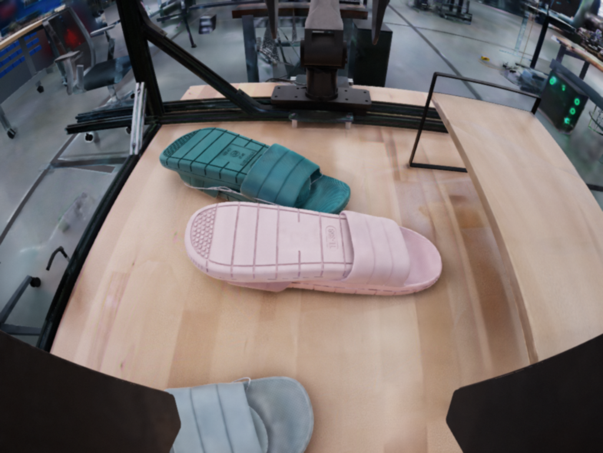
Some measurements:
the move, not forward, that aims the claw at the wooden shelf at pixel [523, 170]?
Answer:
259 mm to the right; 81 mm up.
Along the gripper's pointing direction, would the wooden shelf lie beyond a 100 mm advance? Yes or no?
Answer:
Yes.
State the lateral offset of the pink slipper at pixel [381, 272] with respect to the gripper tips.
Answer:
84 mm to the right.
Which way is the point at [363, 344] from the gripper, left or right?
Answer:
Right.
Tell me the gap between the fingertips and the point at [408, 371].
Answer:
Around 287 mm.
Looking at this frame, how far are the fingertips from the point at [459, 364]?
Answer:
Around 318 mm.
Along the approach direction, how far is the pink slipper at pixel [381, 272] past the fingertips?
Answer:
Around 260 mm.
